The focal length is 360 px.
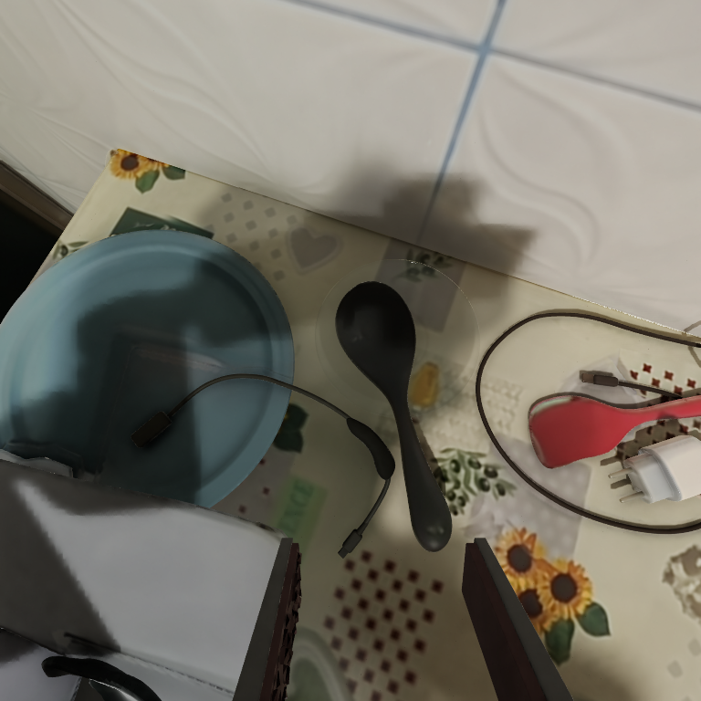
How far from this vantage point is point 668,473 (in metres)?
0.278

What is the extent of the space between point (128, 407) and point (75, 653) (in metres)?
0.167

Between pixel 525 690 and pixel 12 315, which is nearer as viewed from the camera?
pixel 525 690

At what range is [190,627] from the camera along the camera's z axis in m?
0.175

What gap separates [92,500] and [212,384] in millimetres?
159

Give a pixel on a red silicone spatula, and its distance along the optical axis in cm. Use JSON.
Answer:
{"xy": [589, 429], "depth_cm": 30.0}

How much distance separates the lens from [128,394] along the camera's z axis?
312mm

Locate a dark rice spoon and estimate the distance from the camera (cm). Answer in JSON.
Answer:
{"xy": [366, 314], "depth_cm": 31.9}

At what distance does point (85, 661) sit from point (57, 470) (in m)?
0.149

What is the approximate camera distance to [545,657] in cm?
7.9

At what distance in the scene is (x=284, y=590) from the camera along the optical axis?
96 millimetres

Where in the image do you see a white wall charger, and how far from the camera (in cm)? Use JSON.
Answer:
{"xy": [677, 481], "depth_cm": 27.6}

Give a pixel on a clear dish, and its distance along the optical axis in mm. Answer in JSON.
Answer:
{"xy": [424, 290], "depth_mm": 327}

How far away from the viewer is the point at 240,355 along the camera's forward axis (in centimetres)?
32.0

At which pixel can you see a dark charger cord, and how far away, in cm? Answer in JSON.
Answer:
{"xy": [477, 394], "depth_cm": 31.1}

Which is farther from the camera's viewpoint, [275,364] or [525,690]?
[275,364]

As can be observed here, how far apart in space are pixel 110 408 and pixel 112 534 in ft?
0.581

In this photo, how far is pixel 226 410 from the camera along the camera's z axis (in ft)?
1.013

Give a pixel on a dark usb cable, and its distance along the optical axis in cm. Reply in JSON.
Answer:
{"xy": [145, 434], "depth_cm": 29.6}

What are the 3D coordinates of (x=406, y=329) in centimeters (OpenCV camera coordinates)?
(4.9, -1.9, 31.6)

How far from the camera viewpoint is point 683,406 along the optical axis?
0.994ft

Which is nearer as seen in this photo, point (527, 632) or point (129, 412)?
point (527, 632)

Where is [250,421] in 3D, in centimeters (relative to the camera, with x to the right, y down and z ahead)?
(-8.5, 6.0, 30.5)
